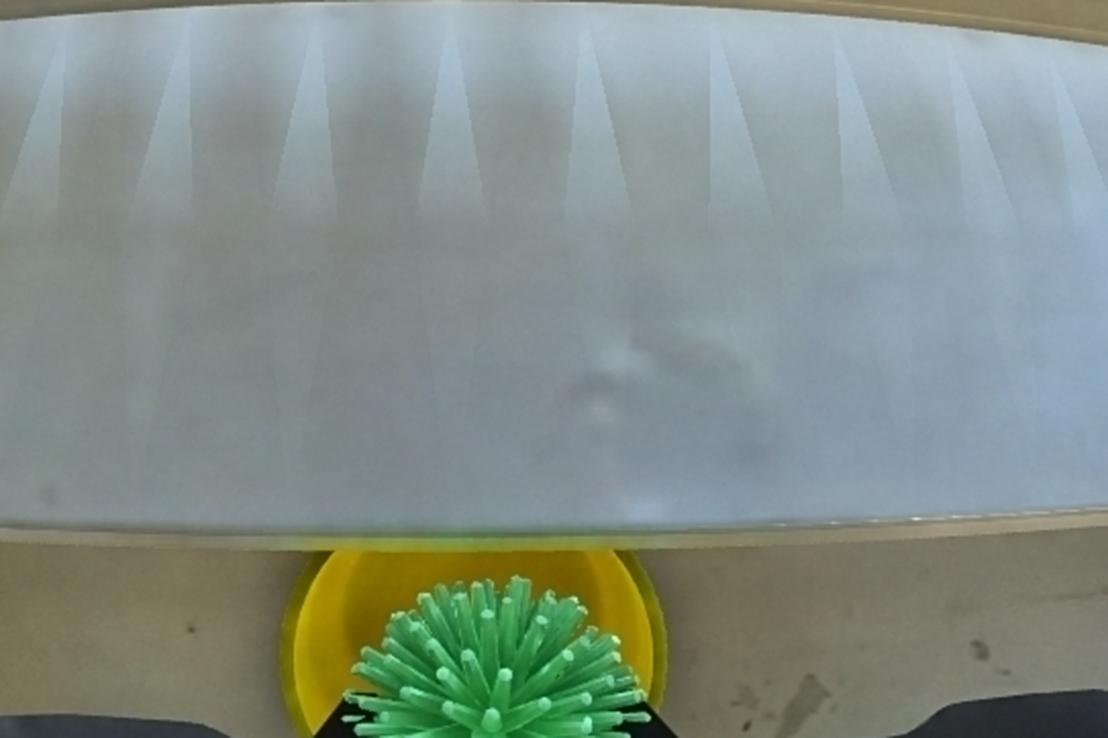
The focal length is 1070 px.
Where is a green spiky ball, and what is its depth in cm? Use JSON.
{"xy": [543, 692], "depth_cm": 12.3}
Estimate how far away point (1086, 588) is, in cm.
19.8
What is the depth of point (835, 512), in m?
0.131
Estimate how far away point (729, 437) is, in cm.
13.4
